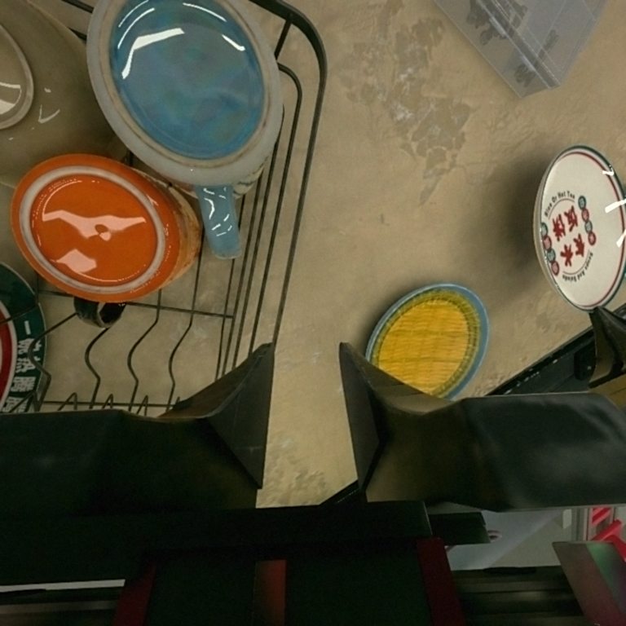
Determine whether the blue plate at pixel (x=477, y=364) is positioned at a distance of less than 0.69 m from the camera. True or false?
True.
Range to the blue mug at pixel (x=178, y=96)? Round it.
0.12 m.
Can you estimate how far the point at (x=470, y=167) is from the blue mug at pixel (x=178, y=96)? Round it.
0.34 m.
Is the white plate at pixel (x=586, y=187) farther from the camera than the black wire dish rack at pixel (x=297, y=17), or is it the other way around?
The white plate.
